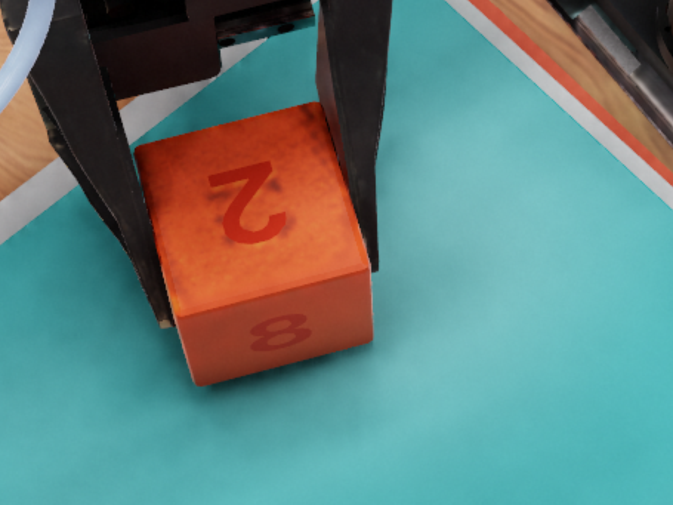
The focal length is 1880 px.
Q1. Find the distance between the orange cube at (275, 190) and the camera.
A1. approximately 57.9 cm

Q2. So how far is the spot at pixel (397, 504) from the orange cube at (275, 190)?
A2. approximately 10.8 cm

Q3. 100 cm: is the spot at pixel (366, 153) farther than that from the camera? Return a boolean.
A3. false

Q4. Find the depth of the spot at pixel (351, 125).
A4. approximately 57.4 cm

